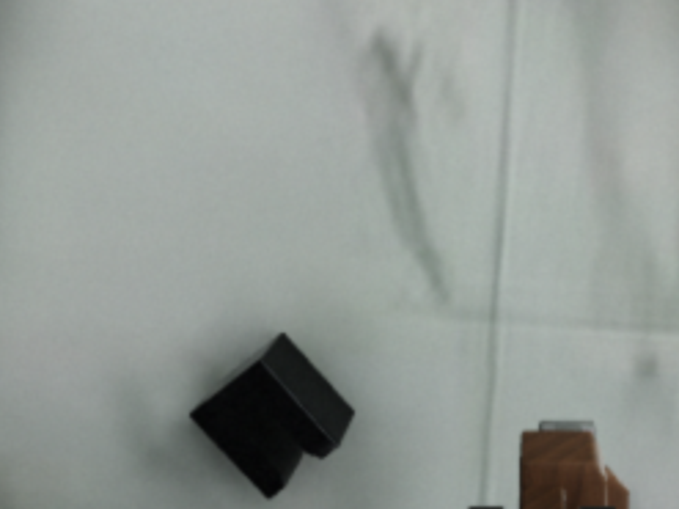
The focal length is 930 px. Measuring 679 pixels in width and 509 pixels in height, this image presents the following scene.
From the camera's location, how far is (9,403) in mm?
270

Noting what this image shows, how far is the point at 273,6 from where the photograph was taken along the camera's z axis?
0.228m

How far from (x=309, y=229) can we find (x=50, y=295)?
0.069 metres

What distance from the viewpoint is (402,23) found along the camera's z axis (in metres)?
0.223

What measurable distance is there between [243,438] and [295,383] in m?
0.018

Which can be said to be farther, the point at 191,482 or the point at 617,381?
the point at 191,482

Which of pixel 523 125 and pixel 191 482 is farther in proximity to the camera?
pixel 191 482

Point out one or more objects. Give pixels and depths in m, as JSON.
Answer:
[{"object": "black angular block", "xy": [246, 419], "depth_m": 0.234}]

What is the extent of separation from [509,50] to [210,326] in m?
0.104

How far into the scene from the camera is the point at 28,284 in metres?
0.260

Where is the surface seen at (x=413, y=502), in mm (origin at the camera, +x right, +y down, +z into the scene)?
(21, 67, 254)

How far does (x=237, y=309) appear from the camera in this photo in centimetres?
25.0

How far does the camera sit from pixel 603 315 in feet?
0.754

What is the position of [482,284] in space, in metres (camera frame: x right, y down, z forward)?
(0.036, 0.008, 0.235)

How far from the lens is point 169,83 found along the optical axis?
0.239m

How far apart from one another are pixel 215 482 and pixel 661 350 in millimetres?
124

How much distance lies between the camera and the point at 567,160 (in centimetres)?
22.2
